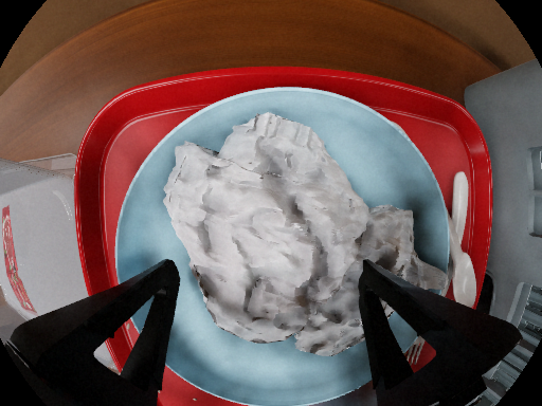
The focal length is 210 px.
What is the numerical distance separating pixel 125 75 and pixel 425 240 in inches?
9.22

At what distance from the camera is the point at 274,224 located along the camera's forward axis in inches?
2.58

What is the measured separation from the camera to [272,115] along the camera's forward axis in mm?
91

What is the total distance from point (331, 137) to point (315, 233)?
0.182 feet

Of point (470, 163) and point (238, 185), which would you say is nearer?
point (238, 185)

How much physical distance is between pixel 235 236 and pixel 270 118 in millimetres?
55

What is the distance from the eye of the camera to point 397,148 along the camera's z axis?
0.307ft

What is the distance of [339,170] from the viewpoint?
0.305 ft

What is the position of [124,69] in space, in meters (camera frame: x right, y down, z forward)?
(-0.111, -0.101, 0.107)

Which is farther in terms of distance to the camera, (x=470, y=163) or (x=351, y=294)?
(x=470, y=163)

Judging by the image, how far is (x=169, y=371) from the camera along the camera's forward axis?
4.32 inches

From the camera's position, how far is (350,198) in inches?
3.30

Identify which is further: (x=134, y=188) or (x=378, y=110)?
(x=378, y=110)

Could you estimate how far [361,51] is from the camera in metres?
0.111

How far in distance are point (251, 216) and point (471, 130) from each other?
17.3 cm

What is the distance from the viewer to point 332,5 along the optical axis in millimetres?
109

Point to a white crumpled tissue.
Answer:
(250, 218)

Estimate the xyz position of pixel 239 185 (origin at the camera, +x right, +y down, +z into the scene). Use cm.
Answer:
(-1.2, -0.7, 7.8)
